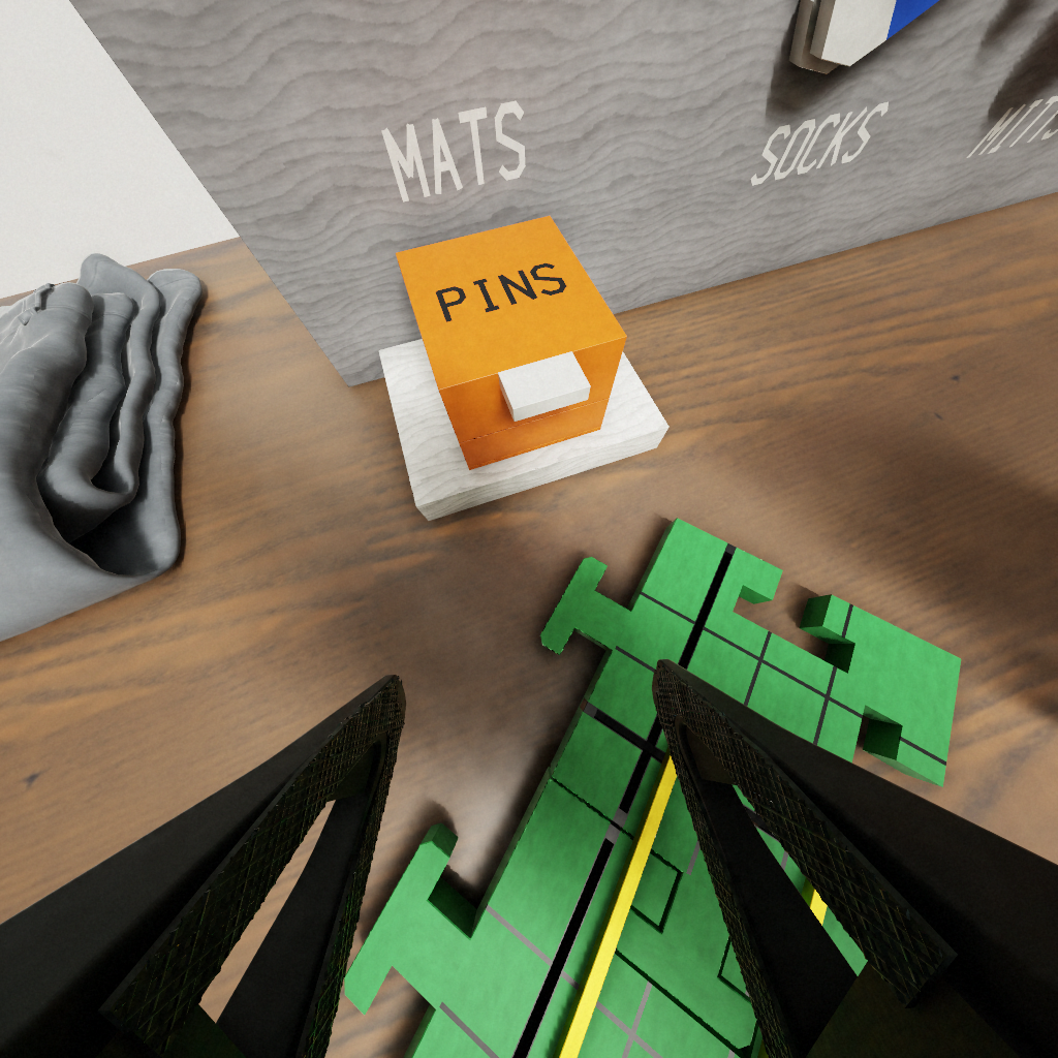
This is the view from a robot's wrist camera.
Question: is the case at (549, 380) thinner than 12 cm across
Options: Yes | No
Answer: Yes

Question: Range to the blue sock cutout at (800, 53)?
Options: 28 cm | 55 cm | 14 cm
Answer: 14 cm

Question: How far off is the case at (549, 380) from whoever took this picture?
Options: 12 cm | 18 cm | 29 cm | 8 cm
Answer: 12 cm

